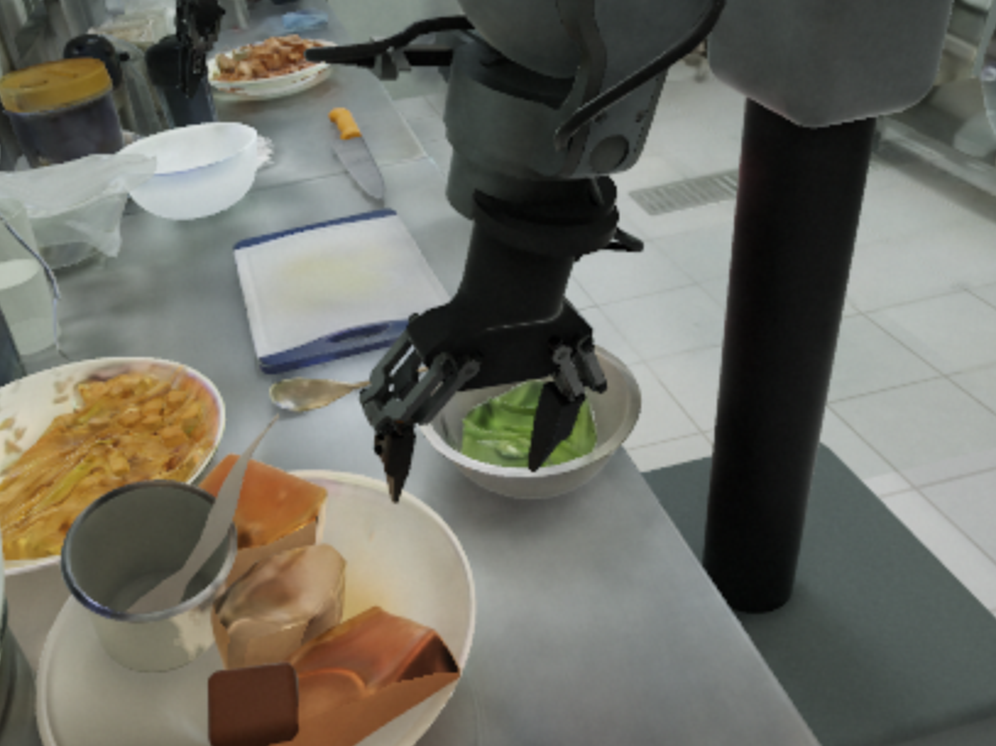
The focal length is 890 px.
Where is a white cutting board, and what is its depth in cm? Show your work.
Position in the image: (380, 282)
Edge pixels: (247, 309), (430, 268)
Size in the image = √((430 − 247)² + (309 − 268)²) = 188 px
True size ≈ 19.7 cm
Distance from the camera = focal length × true size / size in the image = 890 × 19.7 / 188 = 93.3 cm
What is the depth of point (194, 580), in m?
0.595
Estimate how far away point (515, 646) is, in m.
0.555
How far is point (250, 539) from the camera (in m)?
0.552
